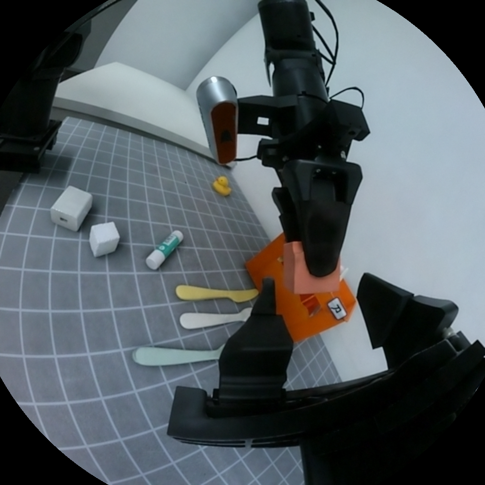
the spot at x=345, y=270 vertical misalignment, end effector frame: 9.6 cm down
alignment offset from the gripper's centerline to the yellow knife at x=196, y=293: 11.8 cm to the left, 9.5 cm down
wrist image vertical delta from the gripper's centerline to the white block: 5.1 cm up
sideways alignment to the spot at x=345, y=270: 13.8 cm to the right
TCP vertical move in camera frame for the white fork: Down
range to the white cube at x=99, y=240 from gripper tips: 22.4 cm
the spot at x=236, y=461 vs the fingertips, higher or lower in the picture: Lower
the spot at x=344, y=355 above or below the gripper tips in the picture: Below
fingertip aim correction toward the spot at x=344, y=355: 19.6 cm to the right, 32.2 cm down
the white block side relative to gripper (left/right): Left
